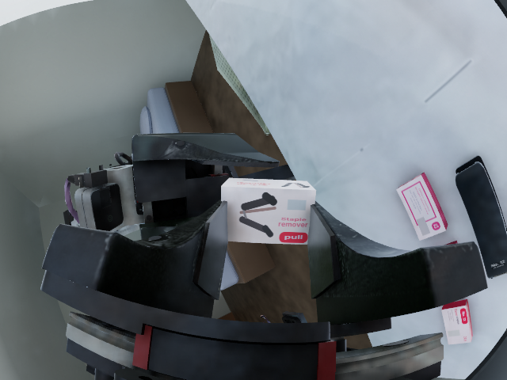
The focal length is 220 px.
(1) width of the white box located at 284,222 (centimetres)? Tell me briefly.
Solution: About 5.1 centimeters.
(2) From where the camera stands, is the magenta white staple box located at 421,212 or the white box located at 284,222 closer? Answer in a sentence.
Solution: I'd say the white box.
